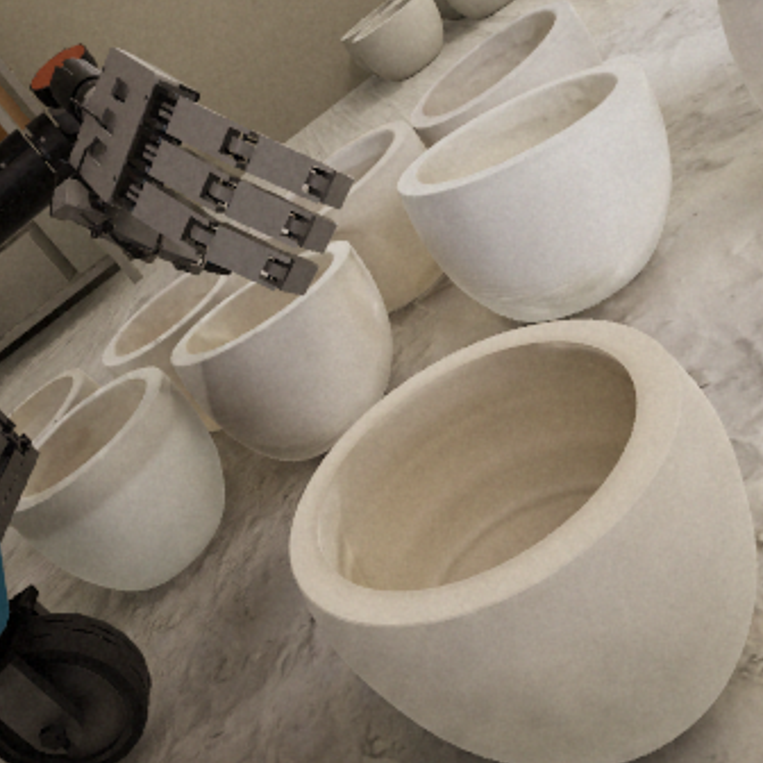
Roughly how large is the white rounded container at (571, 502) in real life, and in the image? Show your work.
Physical size ~ 23.6 cm
Edges: (437, 361), (636, 758)
Size in the image = sqrt((636 - 437)**2 + (758 - 361)**2) = 444 px
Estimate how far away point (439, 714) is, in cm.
38.6
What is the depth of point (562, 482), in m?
0.524
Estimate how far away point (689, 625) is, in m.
0.352
